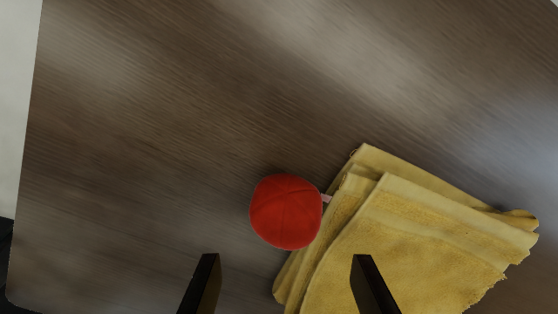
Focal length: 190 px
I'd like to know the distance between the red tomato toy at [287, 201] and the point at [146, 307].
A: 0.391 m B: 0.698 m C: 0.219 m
C: 0.219 m

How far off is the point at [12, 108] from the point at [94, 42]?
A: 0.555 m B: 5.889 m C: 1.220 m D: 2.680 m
C: 1.220 m

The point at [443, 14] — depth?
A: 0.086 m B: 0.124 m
B: 0.124 m

